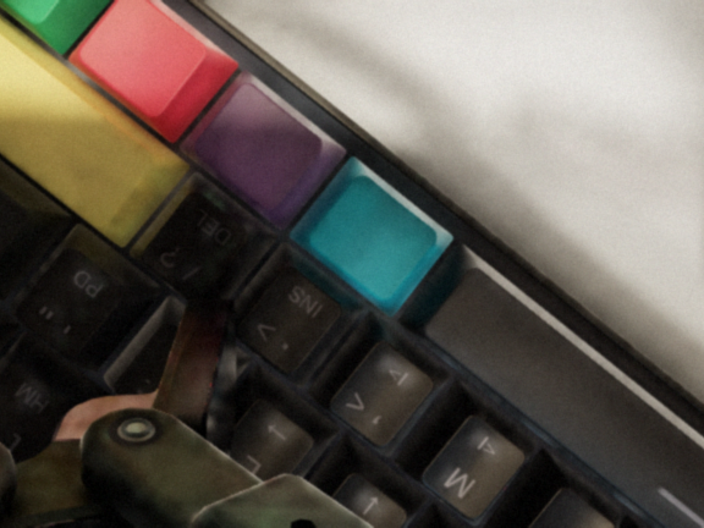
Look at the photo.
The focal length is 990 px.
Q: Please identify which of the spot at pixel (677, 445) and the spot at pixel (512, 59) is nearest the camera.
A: spot at pixel (677, 445)
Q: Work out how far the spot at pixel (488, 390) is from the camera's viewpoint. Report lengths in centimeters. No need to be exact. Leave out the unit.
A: 16
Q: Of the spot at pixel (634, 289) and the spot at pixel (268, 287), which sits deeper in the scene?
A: spot at pixel (634, 289)
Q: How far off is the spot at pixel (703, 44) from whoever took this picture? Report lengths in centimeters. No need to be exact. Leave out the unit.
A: 19
